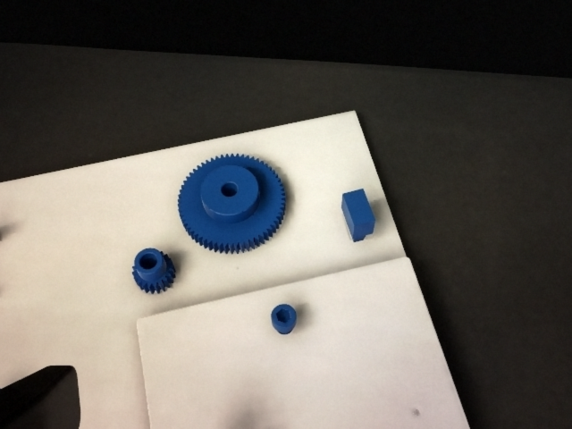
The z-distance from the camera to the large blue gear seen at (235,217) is 37.5 cm.
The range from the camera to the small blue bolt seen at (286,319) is 33.8 cm.
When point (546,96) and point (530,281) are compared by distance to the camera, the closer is point (530,281).
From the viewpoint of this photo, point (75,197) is 40.3 cm away.
